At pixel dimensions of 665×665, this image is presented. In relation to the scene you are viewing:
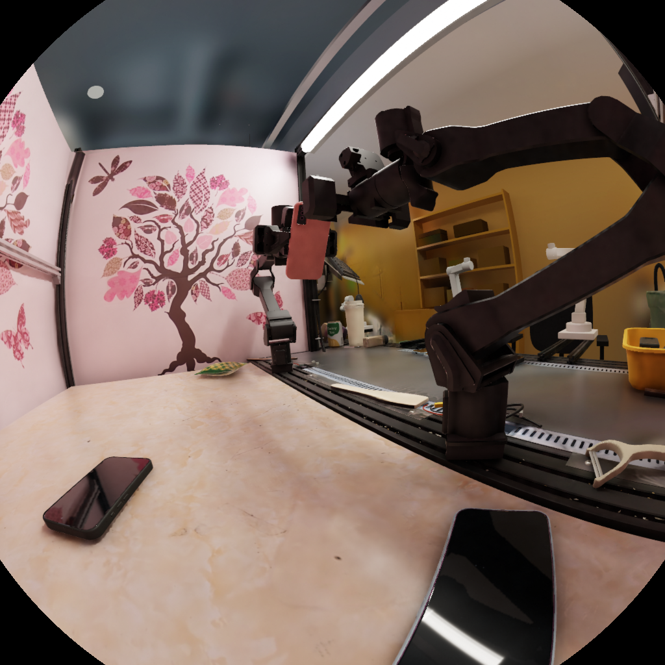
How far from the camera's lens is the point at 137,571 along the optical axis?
0.106m

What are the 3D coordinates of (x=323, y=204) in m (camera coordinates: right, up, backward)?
(-0.012, 0.171, -0.346)

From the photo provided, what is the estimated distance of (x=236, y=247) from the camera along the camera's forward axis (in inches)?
39.88

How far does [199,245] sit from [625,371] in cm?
134.3

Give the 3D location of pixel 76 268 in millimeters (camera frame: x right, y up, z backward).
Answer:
(-950, 238, -702)

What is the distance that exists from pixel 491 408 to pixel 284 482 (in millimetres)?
214

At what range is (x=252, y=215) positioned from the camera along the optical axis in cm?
102.4

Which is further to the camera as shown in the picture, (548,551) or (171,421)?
(171,421)

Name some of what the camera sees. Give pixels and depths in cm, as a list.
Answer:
- tumbler (355, 316): 116.2 cm
- pink phone case (302, 245): 50.0 cm
- cream handled peeler (622, 452): 13.2 cm
- pale wooden spatula (390, 398): 45.1 cm
- light grey phone case (423, 603): 8.8 cm
- black phone case (131, 488): 19.3 cm

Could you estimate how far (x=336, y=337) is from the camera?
3.865ft

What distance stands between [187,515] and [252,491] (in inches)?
2.70

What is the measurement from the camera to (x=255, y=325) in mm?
1070

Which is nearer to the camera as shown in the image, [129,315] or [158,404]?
[158,404]

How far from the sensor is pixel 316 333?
1.152 m

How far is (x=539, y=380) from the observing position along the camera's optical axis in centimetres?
43.2

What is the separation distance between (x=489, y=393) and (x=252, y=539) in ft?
0.785

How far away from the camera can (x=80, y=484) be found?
0.171 meters
